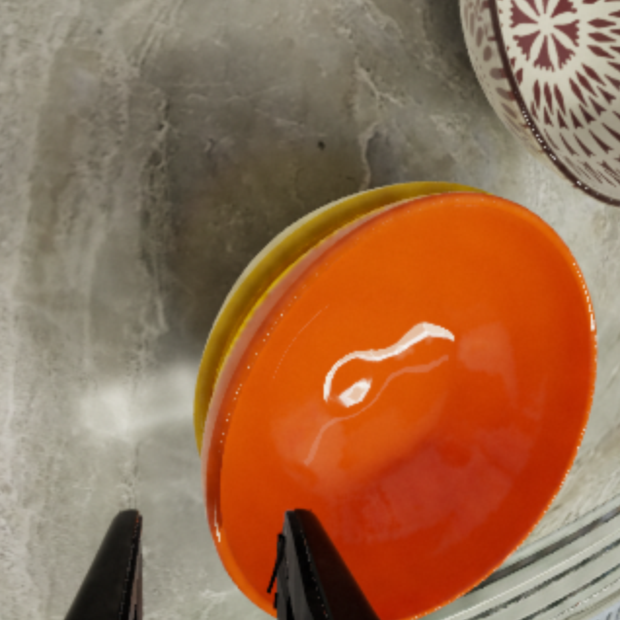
Camera distance of the orange bowl at pixel (x=459, y=348)? Round it.
Answer:
18cm
From where the camera is, is the point at (x=560, y=137) the more distant one compared to the point at (x=558, y=581)?
Answer:
no
Along the viewing direction, how far away is the point at (x=431, y=123)? Round it.
Answer:
19cm
Please verify whether the lens is less than 50cm from the point at (x=581, y=482).
Answer:
yes
What's the depth to the point at (x=494, y=515)? Round it.
Answer:
17cm
Report the point-to-point distance between the orange bowl at pixel (x=459, y=348) and the point at (x=558, y=581). Round it.
Answer:
23cm
If I'm looking through this camera, how far away is the point at (x=182, y=24)? Round it.
Answer:
16cm
